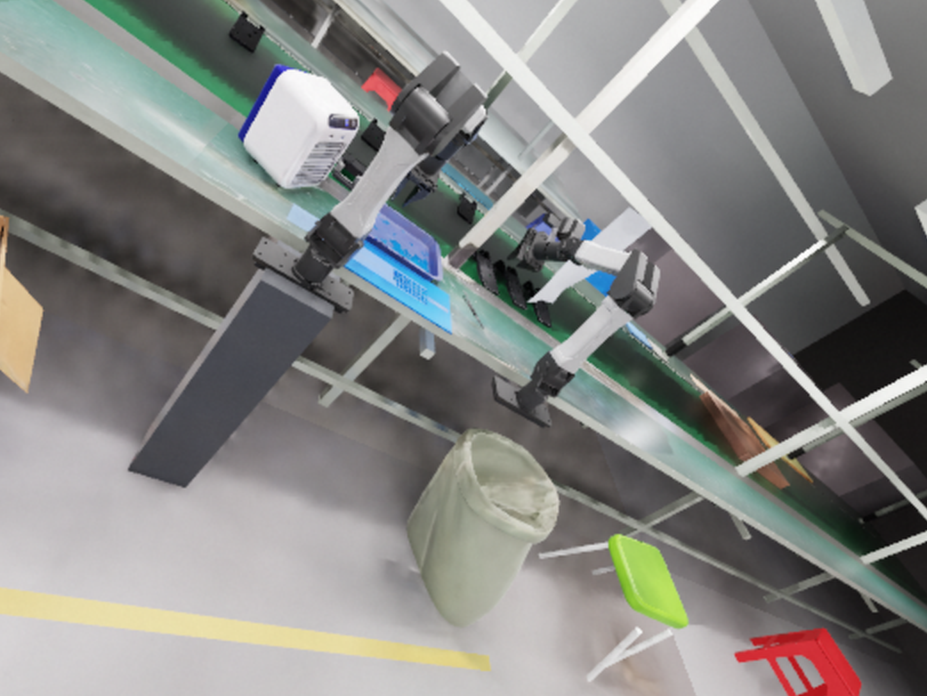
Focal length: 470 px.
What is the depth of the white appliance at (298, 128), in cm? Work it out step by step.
Physical span ≈ 23.8 cm
Opposite edges: (271, 176), (326, 80)
Span in pixels = √((326 - 271)² + (176 - 80)²) = 111 px
Distance = focal length × physical span / span in pixels = 470 × 23.8 / 111 = 100.8 cm
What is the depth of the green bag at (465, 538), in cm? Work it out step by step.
Physical span ≈ 55.8 cm
Opposite edges: (427, 591), (528, 452)
Span in pixels = √((528 - 427)² + (591 - 452)²) = 172 px
Distance = focal length × physical span / span in pixels = 470 × 55.8 / 172 = 152.5 cm
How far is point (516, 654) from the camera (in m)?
1.63
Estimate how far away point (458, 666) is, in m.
1.44
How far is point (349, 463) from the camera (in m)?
1.65
